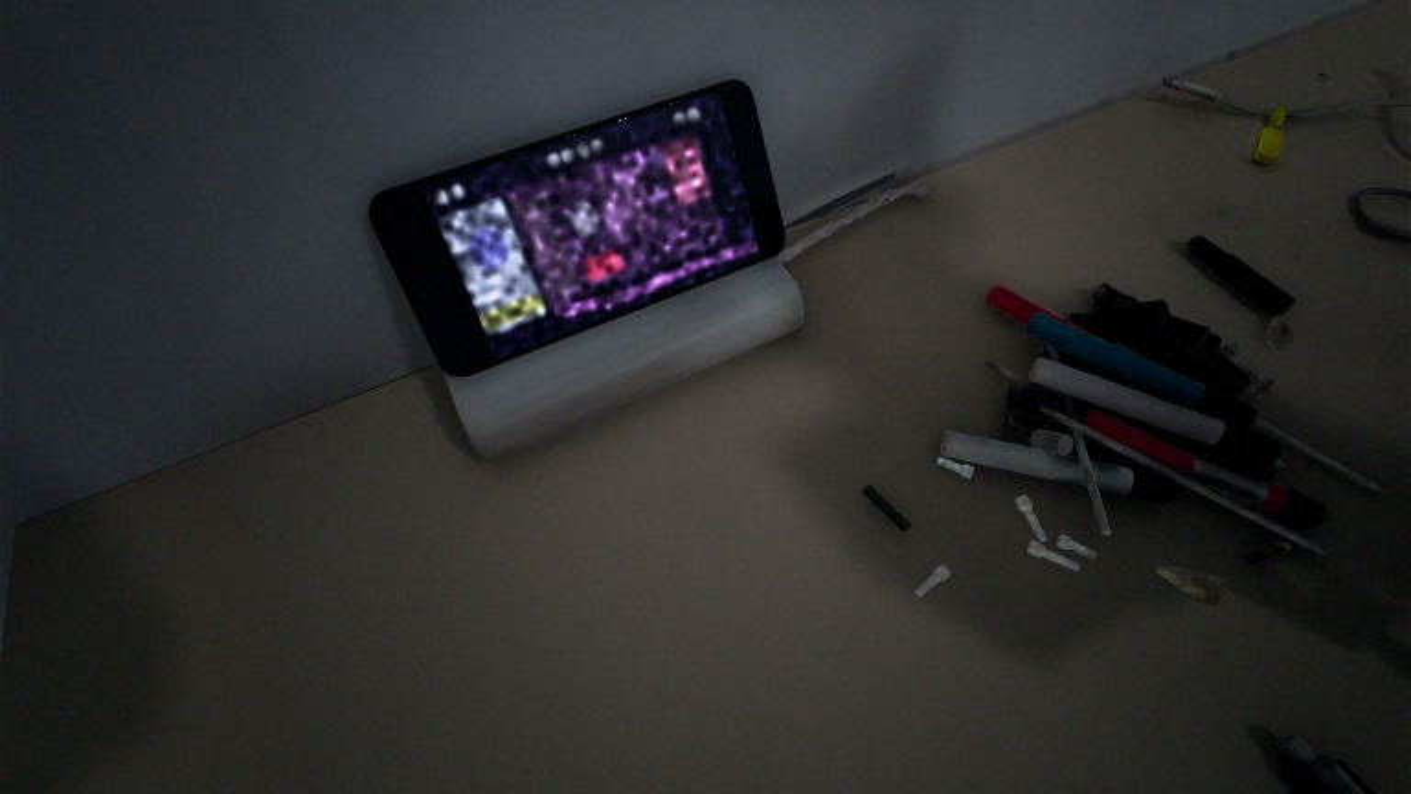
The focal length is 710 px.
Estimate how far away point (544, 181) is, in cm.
26.3
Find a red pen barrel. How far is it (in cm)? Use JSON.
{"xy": [1105, 425], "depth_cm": 25.9}
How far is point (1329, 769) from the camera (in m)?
0.197
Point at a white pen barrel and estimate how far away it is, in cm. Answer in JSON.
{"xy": [1167, 418], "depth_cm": 25.8}
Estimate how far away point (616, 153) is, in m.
0.270
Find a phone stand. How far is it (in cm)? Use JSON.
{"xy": [520, 392], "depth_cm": 27.3}
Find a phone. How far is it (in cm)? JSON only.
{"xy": [702, 215], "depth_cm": 29.0}
